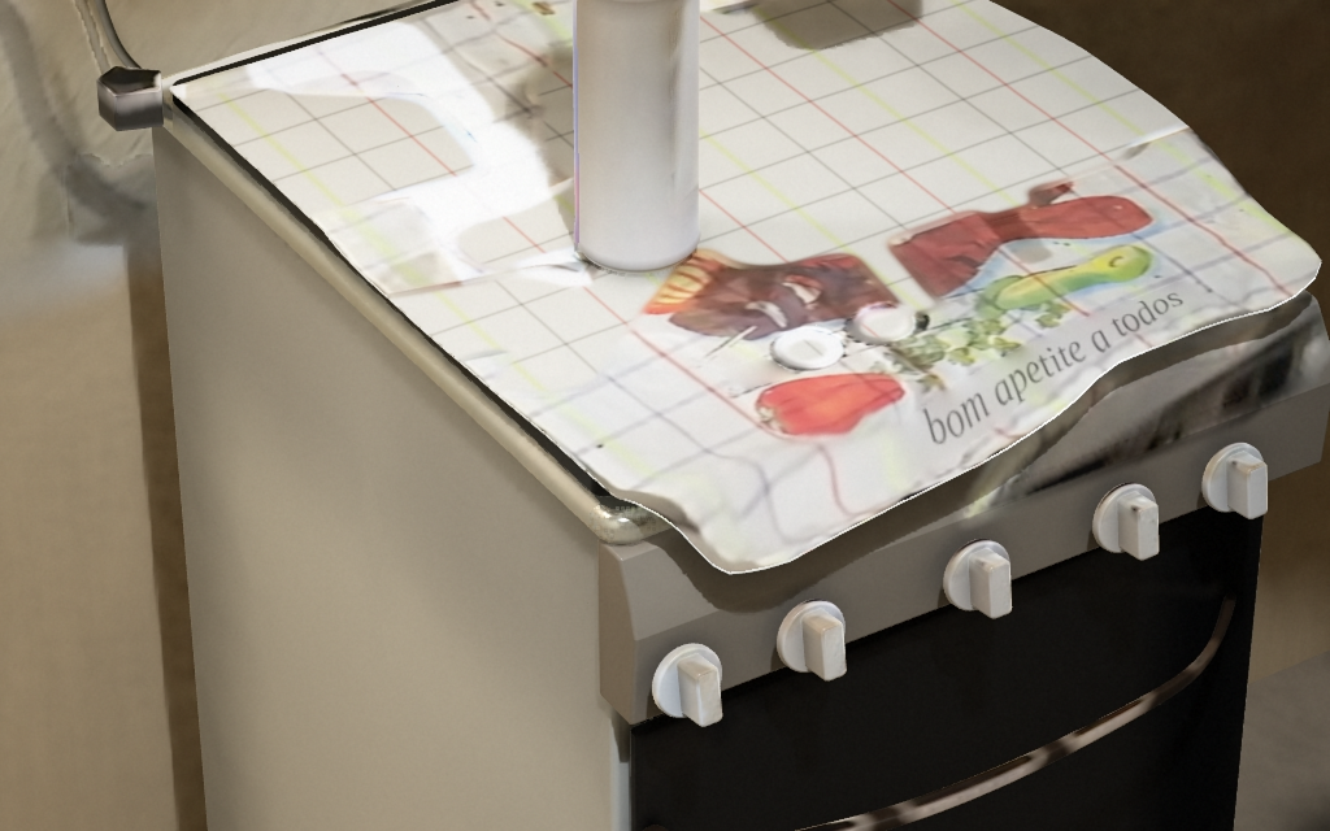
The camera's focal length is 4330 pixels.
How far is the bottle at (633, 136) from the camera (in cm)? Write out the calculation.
True size ≈ 6.1 cm
Opposite edges: (574, 137), (698, 136)
Size in pixels = √((698 - 574)² + (137 - 136)²) = 124 px
Depth = focal length · true size / size in pixels = 4330 · 6.1 / 124 = 213.0 cm
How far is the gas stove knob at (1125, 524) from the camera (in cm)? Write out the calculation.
True size ≈ 3.5 cm
Opposite edges: (1125, 483), (1125, 551)
Size in pixels = 551 - 483 = 68 px
Depth = focal length · true size / size in pixels = 4330 · 3.5 / 68 = 222.9 cm
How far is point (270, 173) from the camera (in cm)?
224.5
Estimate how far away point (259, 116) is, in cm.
229.2
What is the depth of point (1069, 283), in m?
2.160
